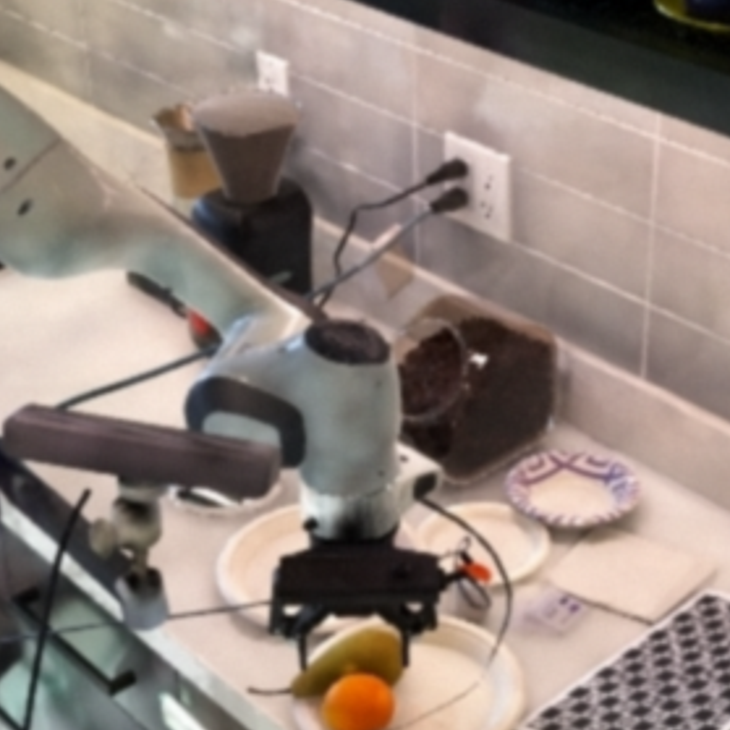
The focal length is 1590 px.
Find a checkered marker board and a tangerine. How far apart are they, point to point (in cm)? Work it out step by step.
Checkered marker board: at (639, 712), depth ≈ 147.6 cm
Tangerine: at (349, 718), depth ≈ 145.8 cm
Gap across the image ≈ 26.7 cm
Depth gap = 147.6 − 145.8 = 1.8 cm
Straight-line distance = √(gap across the image² + depth gap²) = √(26.7² + 1.8²) = 26.8 cm
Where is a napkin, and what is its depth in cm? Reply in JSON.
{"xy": [644, 571], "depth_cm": 171.7}
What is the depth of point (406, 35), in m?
1.980
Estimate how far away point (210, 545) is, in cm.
175.4
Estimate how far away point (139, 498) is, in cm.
100.2
